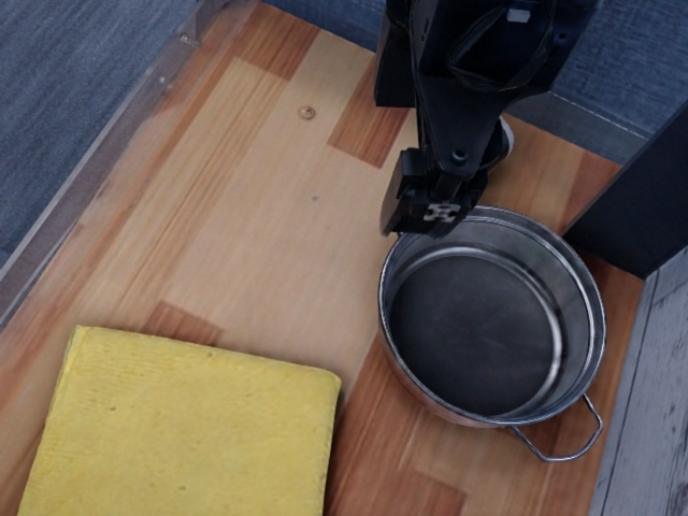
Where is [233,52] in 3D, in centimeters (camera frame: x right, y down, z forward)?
(-5.6, -10.5, 41.0)

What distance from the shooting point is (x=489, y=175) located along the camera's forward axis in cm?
40.6

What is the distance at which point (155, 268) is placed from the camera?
0.35 meters

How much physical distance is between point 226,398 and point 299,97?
162 millimetres

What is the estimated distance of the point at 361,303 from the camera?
1.187ft

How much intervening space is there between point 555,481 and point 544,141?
176 millimetres

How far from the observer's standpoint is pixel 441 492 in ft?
1.09

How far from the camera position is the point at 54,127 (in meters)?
1.05

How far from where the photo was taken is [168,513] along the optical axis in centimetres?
30.0

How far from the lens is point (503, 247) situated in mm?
378

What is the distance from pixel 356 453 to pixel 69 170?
80.7 centimetres

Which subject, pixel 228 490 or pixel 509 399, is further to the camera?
pixel 509 399

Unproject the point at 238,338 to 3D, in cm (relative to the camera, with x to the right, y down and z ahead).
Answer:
(-4.5, 3.4, 34.4)

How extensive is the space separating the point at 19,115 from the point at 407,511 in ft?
2.96

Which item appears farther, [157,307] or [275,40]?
[275,40]

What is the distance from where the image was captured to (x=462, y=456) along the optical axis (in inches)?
13.37
